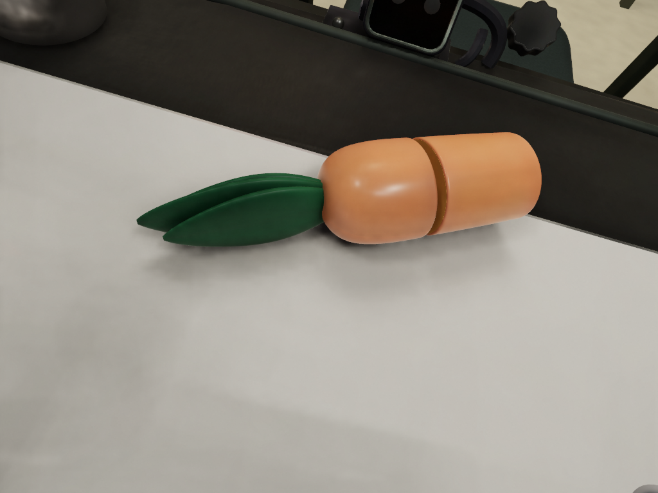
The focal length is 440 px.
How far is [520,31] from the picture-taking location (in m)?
0.240

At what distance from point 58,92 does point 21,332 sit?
0.358ft

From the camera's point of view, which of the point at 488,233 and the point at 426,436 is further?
the point at 488,233

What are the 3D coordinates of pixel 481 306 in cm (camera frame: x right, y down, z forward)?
(5.7, 2.2, 16.5)

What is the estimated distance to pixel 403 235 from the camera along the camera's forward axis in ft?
0.502

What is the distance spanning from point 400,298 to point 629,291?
0.096 meters

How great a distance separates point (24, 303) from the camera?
14.2cm

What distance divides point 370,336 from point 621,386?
0.091m

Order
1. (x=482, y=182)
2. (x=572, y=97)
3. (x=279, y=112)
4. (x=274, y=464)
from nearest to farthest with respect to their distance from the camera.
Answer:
1. (x=274, y=464)
2. (x=482, y=182)
3. (x=279, y=112)
4. (x=572, y=97)

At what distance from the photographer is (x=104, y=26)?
0.224 metres

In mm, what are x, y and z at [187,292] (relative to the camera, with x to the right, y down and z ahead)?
(-49, 16, 151)

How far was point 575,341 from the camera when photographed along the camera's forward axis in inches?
6.41

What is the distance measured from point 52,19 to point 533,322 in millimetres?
244

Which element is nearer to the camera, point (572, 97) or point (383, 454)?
point (383, 454)

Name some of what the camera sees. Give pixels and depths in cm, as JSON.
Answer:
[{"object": "orange toy carrot", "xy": [368, 175], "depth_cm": 14.2}]

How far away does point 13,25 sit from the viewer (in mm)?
201

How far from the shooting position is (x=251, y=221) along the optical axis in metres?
0.149

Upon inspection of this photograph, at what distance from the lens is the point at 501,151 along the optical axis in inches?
6.16
